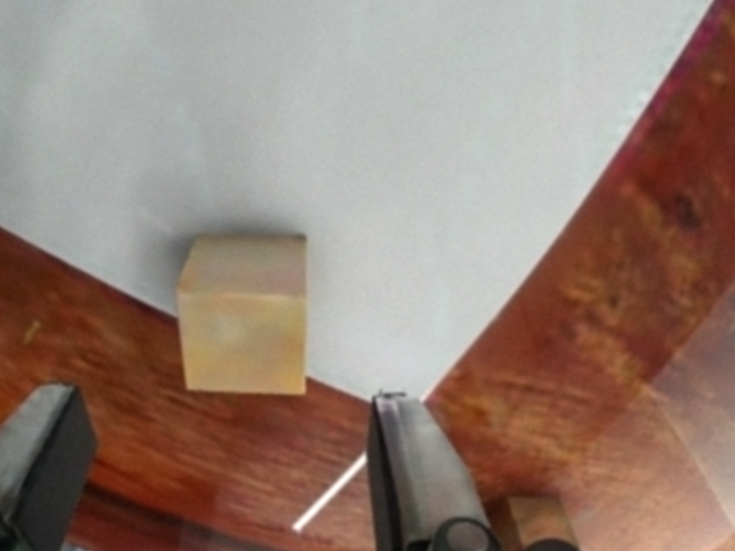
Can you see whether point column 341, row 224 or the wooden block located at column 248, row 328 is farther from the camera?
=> Point column 341, row 224 is the more distant one.
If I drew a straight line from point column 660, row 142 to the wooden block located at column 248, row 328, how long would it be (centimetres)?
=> ~12.6 cm
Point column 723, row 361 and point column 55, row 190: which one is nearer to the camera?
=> Closer: point column 55, row 190
